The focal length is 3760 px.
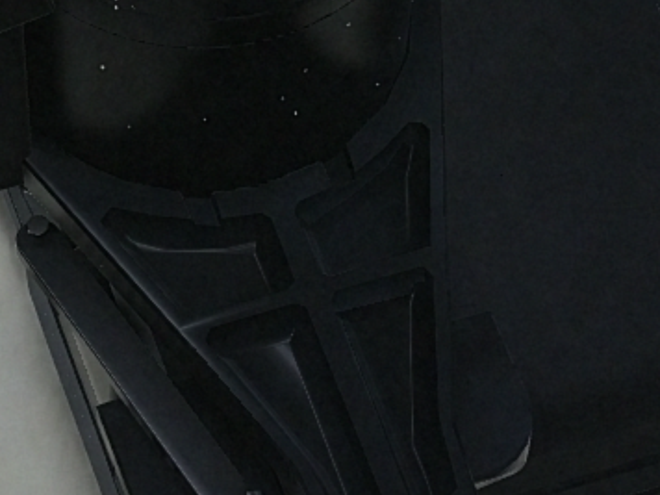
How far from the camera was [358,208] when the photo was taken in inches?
19.59

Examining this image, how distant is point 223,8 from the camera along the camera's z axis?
457 millimetres

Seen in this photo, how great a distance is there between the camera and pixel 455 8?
598 mm

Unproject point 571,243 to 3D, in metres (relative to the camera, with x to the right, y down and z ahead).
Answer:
(0.037, -0.001, 0.578)

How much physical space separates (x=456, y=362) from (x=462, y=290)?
6.4cm

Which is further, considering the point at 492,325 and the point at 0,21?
the point at 492,325

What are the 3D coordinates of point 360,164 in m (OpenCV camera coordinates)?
(0.004, -0.011, 0.496)

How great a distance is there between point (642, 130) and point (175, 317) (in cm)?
13.0

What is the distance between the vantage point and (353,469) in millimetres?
477

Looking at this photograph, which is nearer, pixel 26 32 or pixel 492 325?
pixel 26 32

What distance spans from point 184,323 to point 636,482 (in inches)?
4.96

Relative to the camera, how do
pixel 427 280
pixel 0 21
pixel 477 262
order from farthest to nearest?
pixel 477 262 → pixel 427 280 → pixel 0 21

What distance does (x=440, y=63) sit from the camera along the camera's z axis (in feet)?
1.653

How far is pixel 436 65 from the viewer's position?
504 millimetres

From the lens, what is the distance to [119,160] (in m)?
0.490

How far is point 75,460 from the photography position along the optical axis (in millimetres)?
628

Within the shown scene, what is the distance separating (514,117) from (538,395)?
4.9cm

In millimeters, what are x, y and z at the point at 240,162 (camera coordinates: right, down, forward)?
(-12, -11, 488)

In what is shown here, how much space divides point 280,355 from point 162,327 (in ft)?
0.052

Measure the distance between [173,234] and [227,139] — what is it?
0.057 ft

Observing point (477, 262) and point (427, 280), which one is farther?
point (477, 262)

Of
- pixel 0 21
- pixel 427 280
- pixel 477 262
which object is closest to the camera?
pixel 0 21

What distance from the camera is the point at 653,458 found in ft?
1.910
